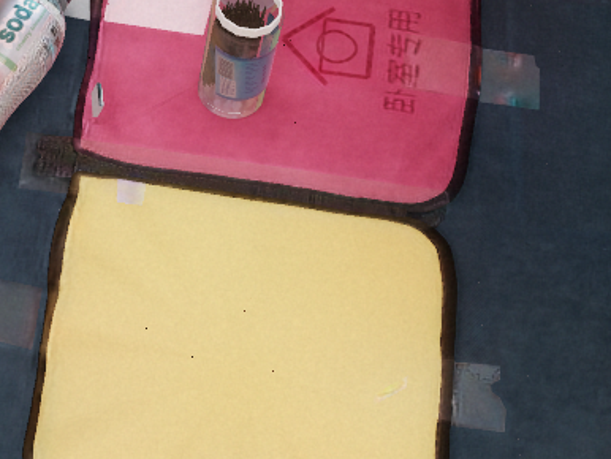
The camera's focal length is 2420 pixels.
What's the z-distance of the yellow mat @ (x=135, y=396) from the camera? Use m.
Measured from the camera, the yellow mat @ (x=135, y=396) is 1.69 metres away.
What depth does the camera see the point at (x=233, y=276) at? Use m.
In this image, the depth of the point at (x=233, y=276) is roughly 1.75 metres.
The point at (x=233, y=276) from the yellow mat @ (x=135, y=396), distance? Use m.
Straight-line distance, the point at (x=233, y=276) to the yellow mat @ (x=135, y=396): 0.12 metres.
If I drew a straight line from the point at (x=144, y=78) to the point at (x=132, y=380), how long would it be? Use m.
A straight line from the point at (x=144, y=78) to the point at (x=132, y=380) would be 0.26 metres long.
Depth of the point at (x=144, y=78) from the viewer? Use m.
Along the camera's viewing axis, the point at (x=144, y=78) is 1.84 metres out.
